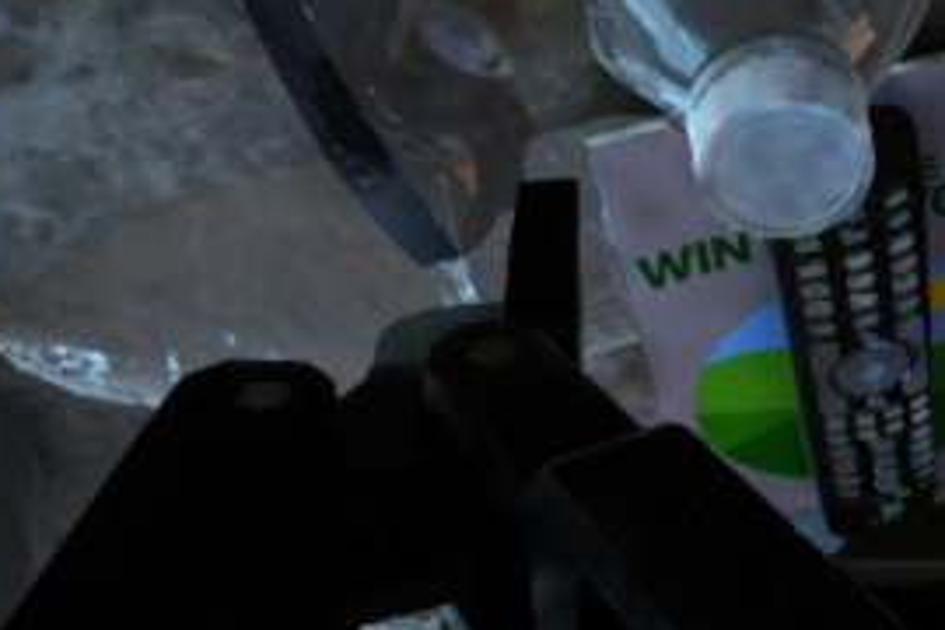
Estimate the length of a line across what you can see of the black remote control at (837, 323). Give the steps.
True size ≈ 4.9 cm
Endpoints: (784, 326), (930, 318)
Apparent size = sqrt((930 - 784)^2 + (326 - 318)^2) = 146 px
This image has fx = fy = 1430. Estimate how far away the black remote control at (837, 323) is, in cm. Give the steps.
Depth = focal length * true size / apparent size = 1430 * 4.9 / 146 = 48.0 cm
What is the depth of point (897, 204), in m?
0.43
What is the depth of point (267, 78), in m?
0.45
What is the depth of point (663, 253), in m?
0.46
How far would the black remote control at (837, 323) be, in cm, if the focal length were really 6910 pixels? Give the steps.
Depth = focal length * true size / apparent size = 6910 * 4.9 / 146 = 231.9 cm
